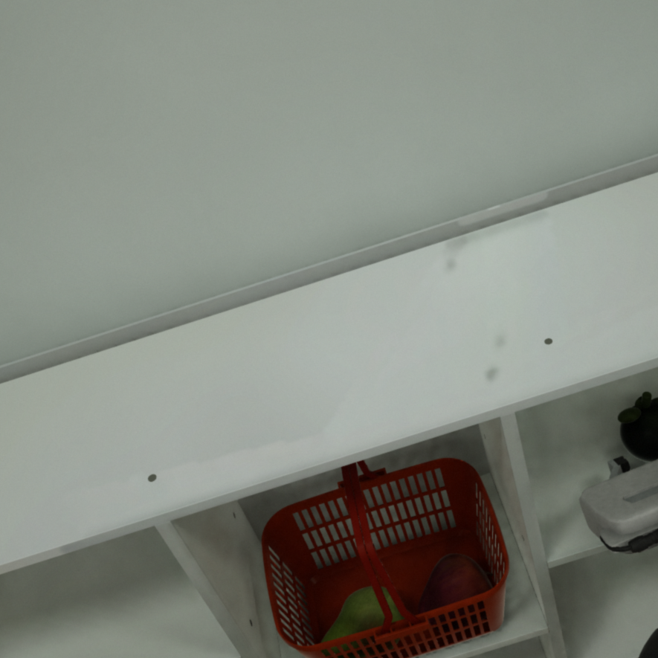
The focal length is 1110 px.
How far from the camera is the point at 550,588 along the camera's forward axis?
1.054m

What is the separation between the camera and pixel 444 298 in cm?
93.8

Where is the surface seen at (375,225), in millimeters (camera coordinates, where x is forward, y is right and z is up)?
(992, 41, 92)

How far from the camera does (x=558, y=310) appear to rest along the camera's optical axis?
0.899 m

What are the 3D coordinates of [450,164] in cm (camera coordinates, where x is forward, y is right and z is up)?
(95.9, 10.5, 14.2)

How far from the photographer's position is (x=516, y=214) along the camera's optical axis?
100.5cm

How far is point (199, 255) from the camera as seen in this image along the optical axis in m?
0.977

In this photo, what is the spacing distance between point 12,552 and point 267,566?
297 mm

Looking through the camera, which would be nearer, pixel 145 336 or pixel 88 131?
pixel 88 131

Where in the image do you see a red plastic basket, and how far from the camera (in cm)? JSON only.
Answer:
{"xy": [418, 556], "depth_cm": 118.9}

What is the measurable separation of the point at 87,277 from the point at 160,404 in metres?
0.132

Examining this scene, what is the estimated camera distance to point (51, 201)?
2.977 ft

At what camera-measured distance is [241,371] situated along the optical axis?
3.086 ft

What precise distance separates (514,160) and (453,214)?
2.92 inches

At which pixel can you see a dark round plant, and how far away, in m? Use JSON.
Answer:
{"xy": [643, 434], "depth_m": 1.029}

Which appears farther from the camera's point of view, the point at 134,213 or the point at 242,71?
the point at 134,213

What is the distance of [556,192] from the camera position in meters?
0.996

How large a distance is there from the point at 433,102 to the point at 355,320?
19.3 centimetres

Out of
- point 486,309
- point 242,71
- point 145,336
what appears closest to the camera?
point 242,71
